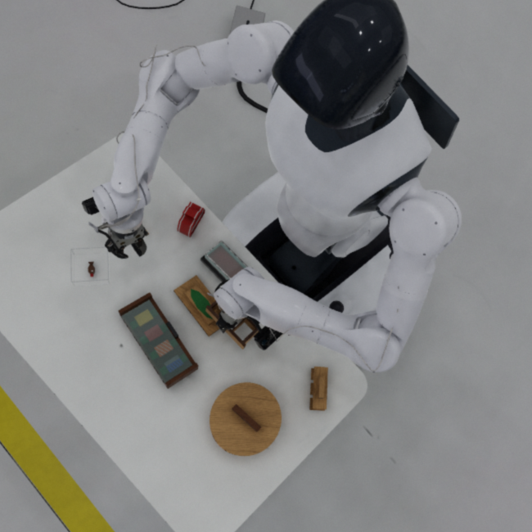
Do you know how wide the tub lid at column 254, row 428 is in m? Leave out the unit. 0.18
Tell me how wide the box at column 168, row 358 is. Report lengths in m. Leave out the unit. 0.09
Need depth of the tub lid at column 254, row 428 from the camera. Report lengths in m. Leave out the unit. 1.50
